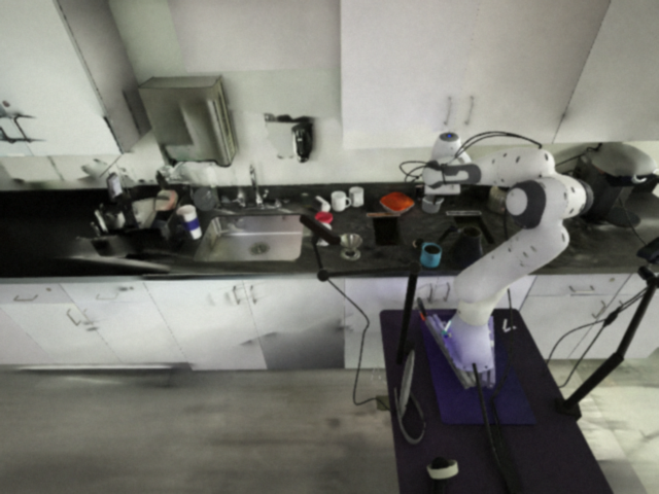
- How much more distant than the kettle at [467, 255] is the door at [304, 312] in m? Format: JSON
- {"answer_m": 0.25}
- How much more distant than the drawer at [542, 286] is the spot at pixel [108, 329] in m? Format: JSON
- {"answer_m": 0.25}
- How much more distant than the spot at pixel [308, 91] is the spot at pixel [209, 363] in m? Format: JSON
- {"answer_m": 0.44}
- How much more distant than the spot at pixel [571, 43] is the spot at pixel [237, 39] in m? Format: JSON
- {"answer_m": 0.29}
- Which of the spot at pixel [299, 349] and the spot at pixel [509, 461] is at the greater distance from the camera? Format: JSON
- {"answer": "spot at pixel [299, 349]"}
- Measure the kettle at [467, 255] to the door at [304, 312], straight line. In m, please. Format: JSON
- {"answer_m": 0.83}
